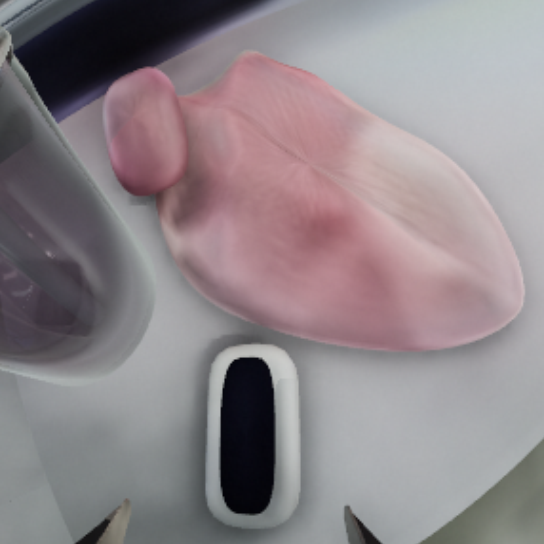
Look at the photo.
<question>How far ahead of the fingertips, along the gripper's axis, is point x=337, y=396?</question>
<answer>5 centimetres</answer>
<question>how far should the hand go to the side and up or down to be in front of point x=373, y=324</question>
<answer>right by 5 centimetres, then up by 4 centimetres</answer>
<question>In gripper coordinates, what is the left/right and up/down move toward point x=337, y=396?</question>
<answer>right by 3 centimetres, then up by 1 centimetre</answer>
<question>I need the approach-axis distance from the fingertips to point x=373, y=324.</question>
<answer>5 centimetres</answer>
